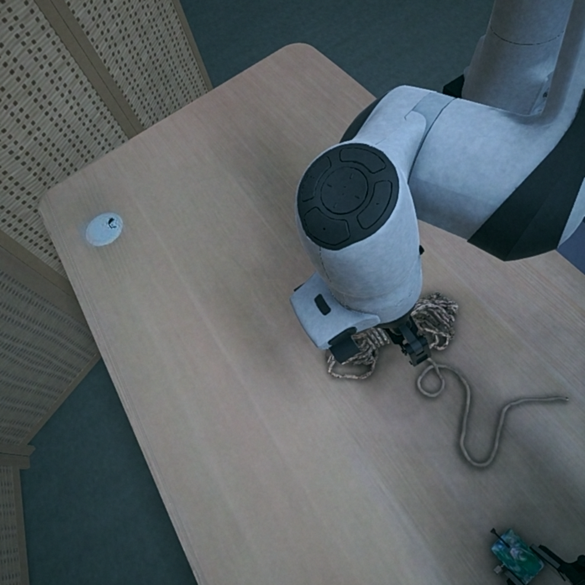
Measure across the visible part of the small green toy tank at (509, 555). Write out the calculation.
Physical span: about 4.8 cm
Opposite edges: (494, 571), (524, 541)
Span in pixels = sqrt((524 - 494)^2 + (571 - 541)^2) = 42 px
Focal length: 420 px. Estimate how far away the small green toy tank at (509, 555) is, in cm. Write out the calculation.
Distance from the camera = focal length * physical span / span in pixels = 420 * 4.8 / 42 = 48.0 cm
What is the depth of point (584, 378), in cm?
56.3
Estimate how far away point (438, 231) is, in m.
0.691
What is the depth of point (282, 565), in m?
0.529
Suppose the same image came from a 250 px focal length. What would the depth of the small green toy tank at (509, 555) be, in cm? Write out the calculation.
Distance from the camera = focal length * physical span / span in pixels = 250 * 4.8 / 42 = 28.6 cm
